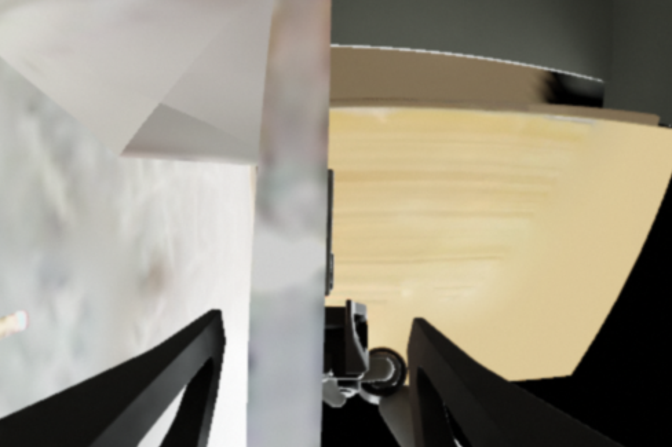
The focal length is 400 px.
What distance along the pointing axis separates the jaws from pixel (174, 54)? around 0.119m
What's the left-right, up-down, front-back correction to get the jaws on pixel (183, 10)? 0.062m left; 0.097m up; 0.090m forward
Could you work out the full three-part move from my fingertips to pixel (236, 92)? 0.054m left; 0.048m up; 0.152m forward
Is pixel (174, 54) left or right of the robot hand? left
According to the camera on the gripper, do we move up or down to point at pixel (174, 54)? up
